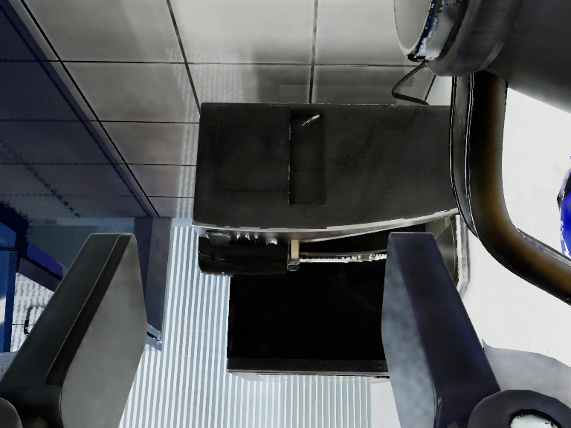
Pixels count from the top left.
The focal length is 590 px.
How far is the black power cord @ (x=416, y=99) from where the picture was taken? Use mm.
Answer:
approximately 872 millimeters
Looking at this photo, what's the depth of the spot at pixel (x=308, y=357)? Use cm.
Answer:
approximately 93.0 centimeters
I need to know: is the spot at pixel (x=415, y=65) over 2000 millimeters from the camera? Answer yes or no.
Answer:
no
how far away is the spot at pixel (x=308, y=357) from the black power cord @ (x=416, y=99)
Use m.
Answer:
approximately 0.430 meters
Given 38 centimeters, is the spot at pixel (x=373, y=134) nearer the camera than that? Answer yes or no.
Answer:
no
